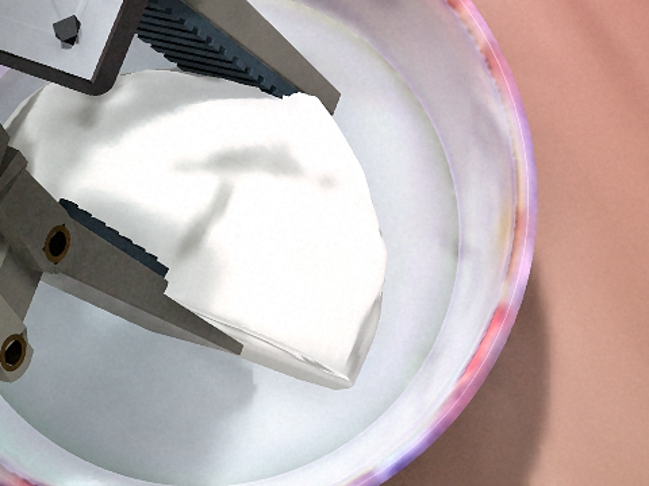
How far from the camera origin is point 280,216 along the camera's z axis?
0.581 meters

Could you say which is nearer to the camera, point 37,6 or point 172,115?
point 37,6

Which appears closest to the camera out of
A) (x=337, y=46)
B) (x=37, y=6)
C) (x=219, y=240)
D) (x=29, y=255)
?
(x=37, y=6)

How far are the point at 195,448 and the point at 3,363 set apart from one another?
82 mm

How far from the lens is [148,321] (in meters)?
0.591

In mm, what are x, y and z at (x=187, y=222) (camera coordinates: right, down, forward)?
(-23, -3, 579)

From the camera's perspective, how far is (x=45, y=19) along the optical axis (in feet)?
1.591

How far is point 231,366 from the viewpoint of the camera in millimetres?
615

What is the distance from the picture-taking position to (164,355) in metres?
0.616

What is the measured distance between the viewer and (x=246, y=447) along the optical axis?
61.3cm

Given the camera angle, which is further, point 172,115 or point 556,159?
point 556,159

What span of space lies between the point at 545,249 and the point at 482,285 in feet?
0.161

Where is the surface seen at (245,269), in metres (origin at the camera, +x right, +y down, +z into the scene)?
(-0.013, 0.004, 0.578)

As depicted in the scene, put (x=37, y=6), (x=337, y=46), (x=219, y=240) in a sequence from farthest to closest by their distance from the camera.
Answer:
(x=337, y=46) > (x=219, y=240) > (x=37, y=6)

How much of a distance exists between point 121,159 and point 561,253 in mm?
104

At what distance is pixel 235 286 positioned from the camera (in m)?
0.577

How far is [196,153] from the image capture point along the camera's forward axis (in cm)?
58.4

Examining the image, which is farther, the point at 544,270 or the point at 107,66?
the point at 544,270

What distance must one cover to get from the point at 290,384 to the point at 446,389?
3.6 centimetres

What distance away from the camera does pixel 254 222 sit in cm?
58.0

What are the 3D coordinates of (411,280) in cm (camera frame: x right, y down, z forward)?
(1.5, 0.7, 61.8)

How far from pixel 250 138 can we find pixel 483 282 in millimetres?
49

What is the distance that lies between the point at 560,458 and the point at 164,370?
0.078 meters
